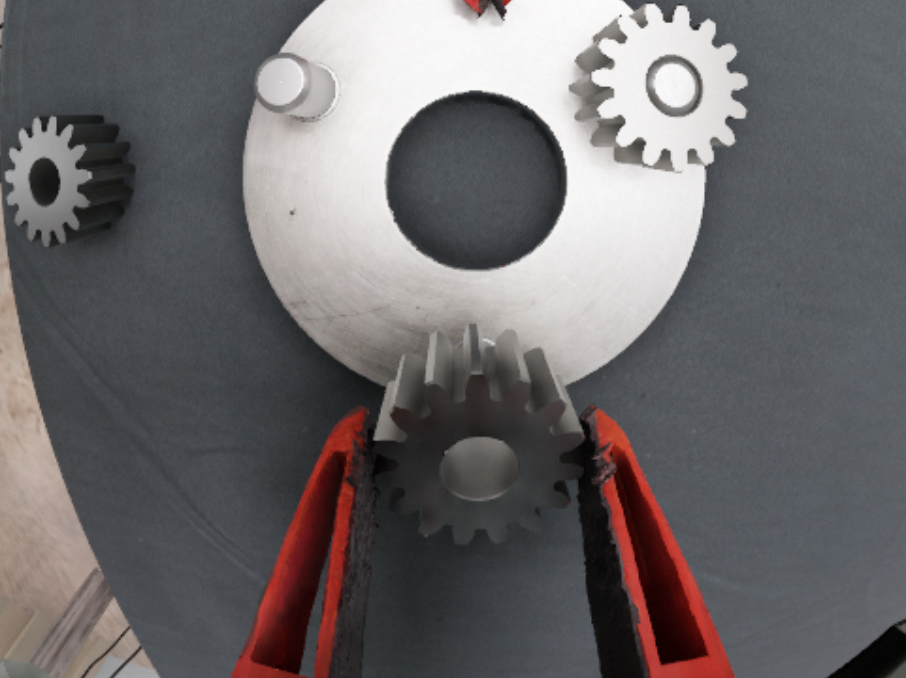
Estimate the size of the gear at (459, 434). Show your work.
True size ≈ 4.0 cm
Edge pixels: (375, 434), (583, 434)
Apparent size = 583 - 375 = 208 px
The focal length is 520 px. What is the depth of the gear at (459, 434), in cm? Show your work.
Distance from the camera = focal length · true size / apparent size = 520 · 4.0 / 208 = 10.0 cm
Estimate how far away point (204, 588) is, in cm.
20.5
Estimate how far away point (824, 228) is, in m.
0.150
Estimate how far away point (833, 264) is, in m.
0.153
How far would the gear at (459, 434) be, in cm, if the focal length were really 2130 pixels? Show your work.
Distance from the camera = focal length · true size / apparent size = 2130 · 4.0 / 208 = 41.0 cm
